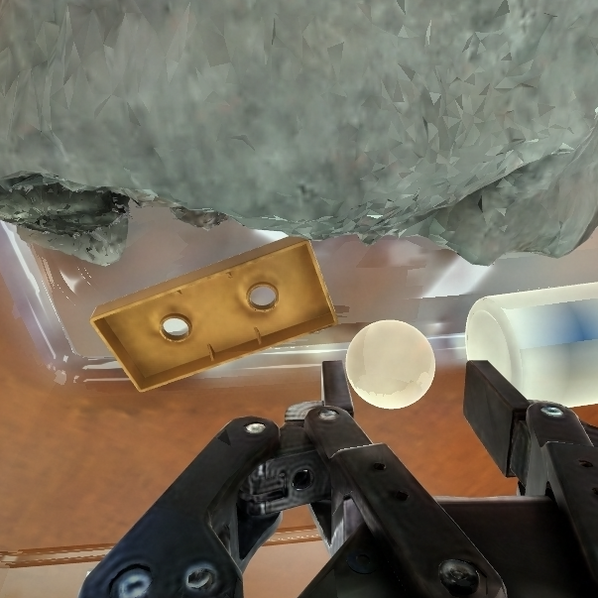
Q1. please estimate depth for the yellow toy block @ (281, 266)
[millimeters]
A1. 180 millimeters, roughly.

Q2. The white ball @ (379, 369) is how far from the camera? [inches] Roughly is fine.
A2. Approximately 7 inches.

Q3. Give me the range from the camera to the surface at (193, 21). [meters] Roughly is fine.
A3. The depth is 0.10 meters.

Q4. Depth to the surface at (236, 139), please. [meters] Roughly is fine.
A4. It's 0.10 meters away.

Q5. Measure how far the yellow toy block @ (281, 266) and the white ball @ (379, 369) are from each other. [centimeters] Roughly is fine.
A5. My estimate is 5 centimeters.

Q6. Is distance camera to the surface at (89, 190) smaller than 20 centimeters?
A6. Yes

